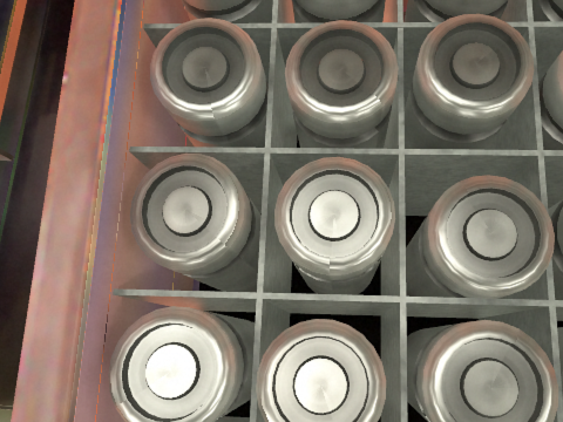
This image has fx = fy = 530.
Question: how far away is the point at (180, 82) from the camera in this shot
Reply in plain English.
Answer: It's 6 in away.

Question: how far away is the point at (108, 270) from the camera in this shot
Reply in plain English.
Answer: It's 6 in away.

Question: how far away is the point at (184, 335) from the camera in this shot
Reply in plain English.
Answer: It's 6 in away.

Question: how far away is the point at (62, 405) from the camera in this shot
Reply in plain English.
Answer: It's 5 in away.

